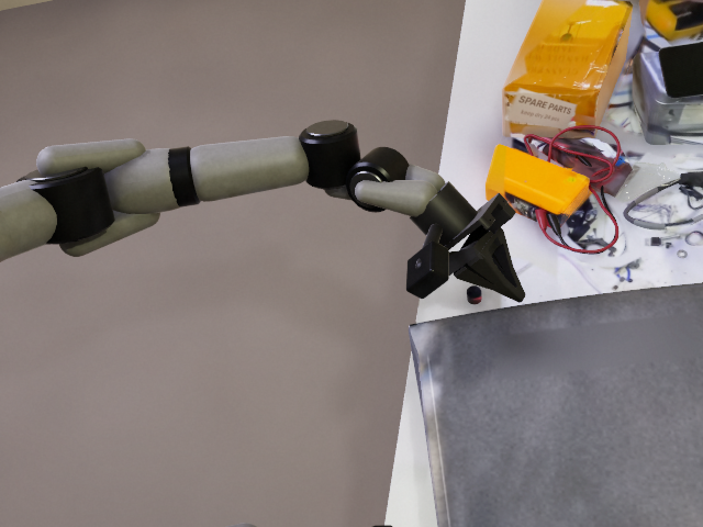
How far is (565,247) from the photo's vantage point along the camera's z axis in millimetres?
928

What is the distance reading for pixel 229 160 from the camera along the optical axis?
2.725ft

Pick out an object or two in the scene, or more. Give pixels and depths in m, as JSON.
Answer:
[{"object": "orange multimeter", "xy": [551, 183], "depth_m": 0.983}, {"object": "small clear plastic bag", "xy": [644, 171], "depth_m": 0.994}]

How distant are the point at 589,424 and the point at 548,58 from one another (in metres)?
0.501

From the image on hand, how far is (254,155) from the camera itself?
833mm

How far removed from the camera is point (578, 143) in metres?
1.039

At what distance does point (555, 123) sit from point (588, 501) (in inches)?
20.68

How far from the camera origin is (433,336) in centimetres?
82.0

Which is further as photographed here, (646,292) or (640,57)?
(640,57)

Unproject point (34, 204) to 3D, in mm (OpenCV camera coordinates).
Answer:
(-308, -57, 765)

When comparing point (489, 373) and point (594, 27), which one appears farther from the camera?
point (594, 27)

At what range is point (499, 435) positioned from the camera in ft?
2.456

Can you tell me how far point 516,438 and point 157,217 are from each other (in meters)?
0.444

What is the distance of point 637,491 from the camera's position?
69.9 cm

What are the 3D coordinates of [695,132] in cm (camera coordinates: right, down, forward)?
(44.1, -16.8, 100.7)

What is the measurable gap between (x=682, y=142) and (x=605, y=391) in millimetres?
432

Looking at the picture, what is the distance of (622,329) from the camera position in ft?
2.589

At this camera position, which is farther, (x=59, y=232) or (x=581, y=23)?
(x=581, y=23)
